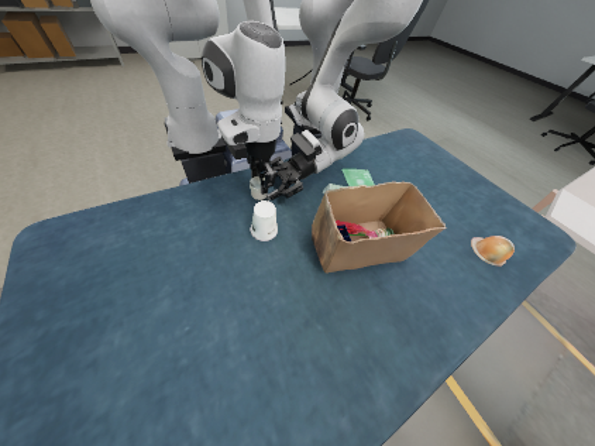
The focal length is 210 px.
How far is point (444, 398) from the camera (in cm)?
100.8
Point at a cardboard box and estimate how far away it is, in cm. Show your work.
Pixel: (368, 201)
Edge pixels: (370, 186), (383, 263)
Apparent size = √((383 - 370)² + (263 - 186)²) = 78 px
Actual size ≈ 19.4 cm
Depth = focal length · actual size / apparent size = 210 · 19.4 / 78 = 52.2 cm
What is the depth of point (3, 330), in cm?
38.4
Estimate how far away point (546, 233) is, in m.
0.680
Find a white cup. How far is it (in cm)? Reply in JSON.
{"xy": [262, 218], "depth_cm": 49.3}
